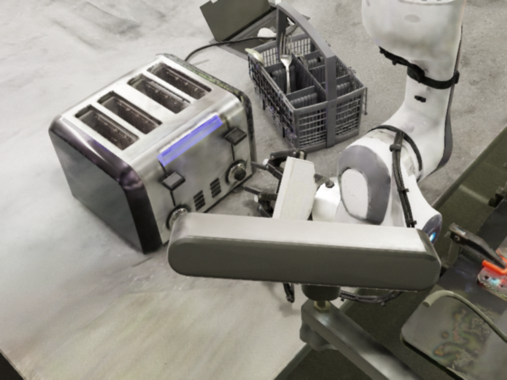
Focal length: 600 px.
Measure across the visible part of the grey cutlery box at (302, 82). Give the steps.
Real span ≈ 25.9 cm
Opposite edges: (272, 41), (345, 141)
Span in the image = sqrt((345 - 272)^2 + (141 - 41)^2) = 124 px
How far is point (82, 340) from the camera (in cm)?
92.2
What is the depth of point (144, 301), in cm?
96.1
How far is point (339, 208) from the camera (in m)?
0.859
